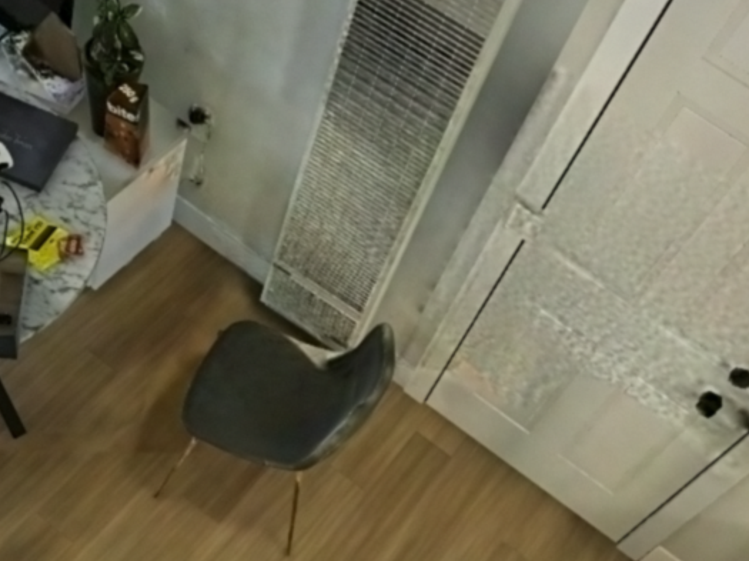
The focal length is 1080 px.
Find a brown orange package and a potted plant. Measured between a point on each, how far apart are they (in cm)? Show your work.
Brown orange package: pixel (136, 126), depth ≈ 312.7 cm
Potted plant: pixel (102, 59), depth ≈ 309.1 cm
Difference in the image plane ≈ 20.6 cm
Depth difference = 312.7 − 309.1 = 3.6 cm
Total distance = √(difference in the image plane² + depth difference²) = √(20.6² + 3.6²) = 20.9 cm
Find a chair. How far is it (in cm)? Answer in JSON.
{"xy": [307, 401], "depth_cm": 318.0}
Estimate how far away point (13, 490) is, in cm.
335.7
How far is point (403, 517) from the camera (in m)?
3.562
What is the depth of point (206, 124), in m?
3.536
